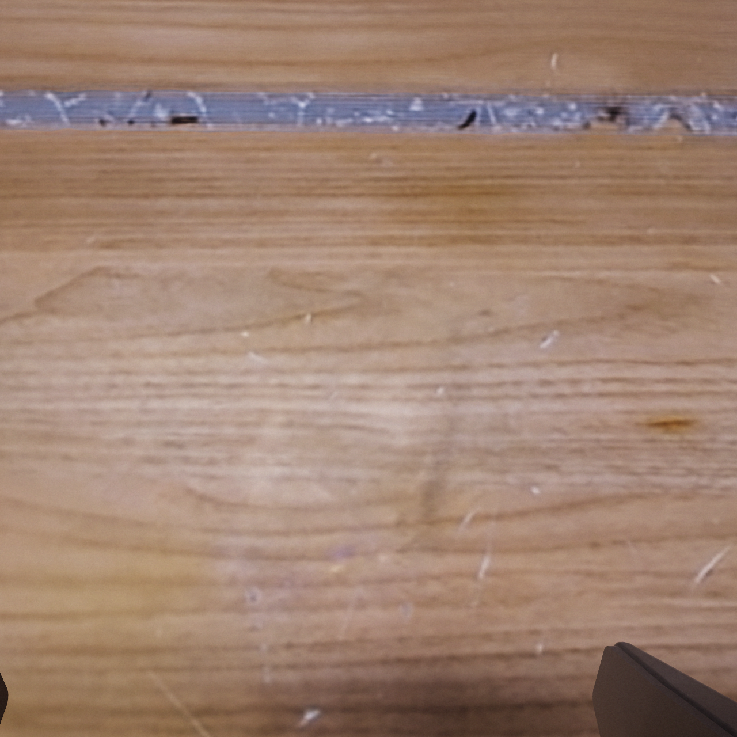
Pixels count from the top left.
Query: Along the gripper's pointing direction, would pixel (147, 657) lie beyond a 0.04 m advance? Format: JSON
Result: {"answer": true}
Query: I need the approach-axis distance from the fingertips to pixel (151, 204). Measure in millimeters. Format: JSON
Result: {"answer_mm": 236}
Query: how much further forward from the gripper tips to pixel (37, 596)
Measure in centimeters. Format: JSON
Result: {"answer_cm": 10.2}
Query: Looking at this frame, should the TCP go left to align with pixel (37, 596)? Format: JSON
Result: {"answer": true}
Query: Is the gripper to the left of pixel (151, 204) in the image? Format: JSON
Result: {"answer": false}
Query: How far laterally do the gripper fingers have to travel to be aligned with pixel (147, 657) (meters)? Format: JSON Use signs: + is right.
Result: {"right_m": -0.055}
